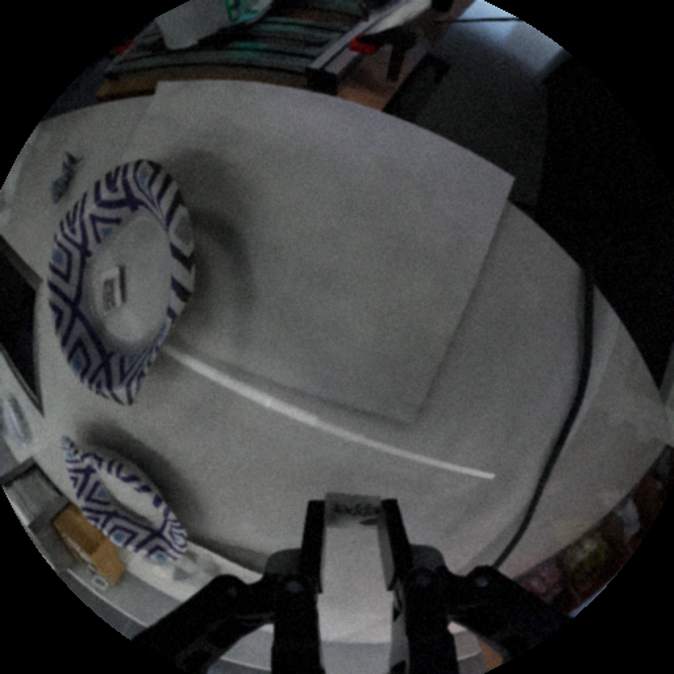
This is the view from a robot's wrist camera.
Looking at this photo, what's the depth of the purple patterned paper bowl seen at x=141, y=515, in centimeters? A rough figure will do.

About 16 cm from the camera.

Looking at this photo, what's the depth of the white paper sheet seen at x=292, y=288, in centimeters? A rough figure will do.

About 14 cm from the camera.

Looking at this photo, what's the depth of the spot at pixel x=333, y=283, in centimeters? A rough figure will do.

About 14 cm from the camera.

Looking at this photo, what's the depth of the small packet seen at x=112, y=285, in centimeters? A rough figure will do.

About 13 cm from the camera.

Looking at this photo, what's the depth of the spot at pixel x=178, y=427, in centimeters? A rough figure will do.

About 15 cm from the camera.

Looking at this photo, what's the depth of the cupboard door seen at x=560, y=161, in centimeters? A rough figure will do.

About 68 cm from the camera.

